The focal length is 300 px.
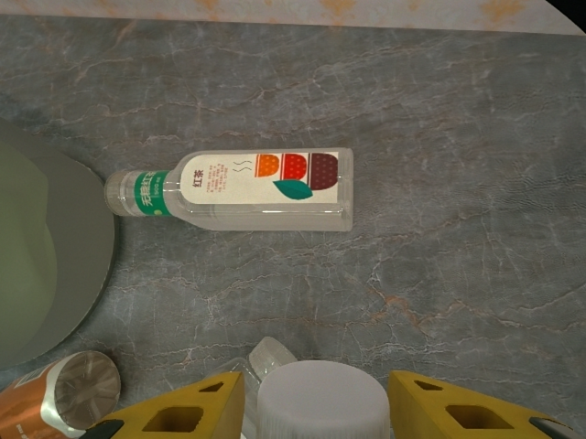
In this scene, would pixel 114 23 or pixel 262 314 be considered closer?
pixel 262 314

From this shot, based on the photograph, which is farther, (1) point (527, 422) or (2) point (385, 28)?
(2) point (385, 28)

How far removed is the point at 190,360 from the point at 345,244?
0.163m

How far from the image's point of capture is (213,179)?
0.225m

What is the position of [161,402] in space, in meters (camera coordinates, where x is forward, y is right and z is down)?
(0.071, -0.031, 0.043)

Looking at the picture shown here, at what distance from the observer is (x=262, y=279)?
0.261 m

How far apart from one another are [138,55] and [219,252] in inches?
10.17

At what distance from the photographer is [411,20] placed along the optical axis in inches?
11.39

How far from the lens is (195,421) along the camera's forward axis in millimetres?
71

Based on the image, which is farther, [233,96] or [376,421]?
[233,96]

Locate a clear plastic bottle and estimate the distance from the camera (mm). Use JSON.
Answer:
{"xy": [322, 179], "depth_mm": 209}

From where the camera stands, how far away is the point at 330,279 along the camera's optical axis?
0.824 ft

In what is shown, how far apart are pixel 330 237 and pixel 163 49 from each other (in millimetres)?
289

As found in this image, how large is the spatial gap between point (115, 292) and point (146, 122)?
17.8 centimetres

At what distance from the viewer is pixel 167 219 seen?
0.292m

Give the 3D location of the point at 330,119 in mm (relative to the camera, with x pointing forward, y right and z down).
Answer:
(287, 35, -95)

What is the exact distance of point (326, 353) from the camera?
0.781 feet

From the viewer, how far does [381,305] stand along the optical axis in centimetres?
23.9
